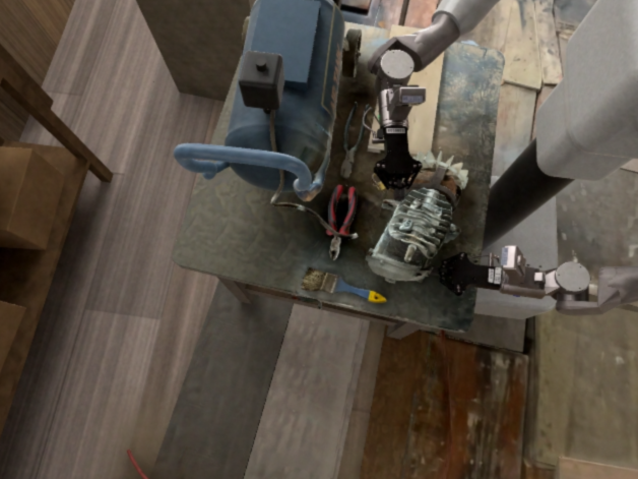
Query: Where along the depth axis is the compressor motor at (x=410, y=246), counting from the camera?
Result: around 0.794 m
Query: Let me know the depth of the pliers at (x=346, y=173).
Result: around 1.100 m
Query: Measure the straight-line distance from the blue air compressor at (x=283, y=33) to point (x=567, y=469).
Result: around 1.698 m
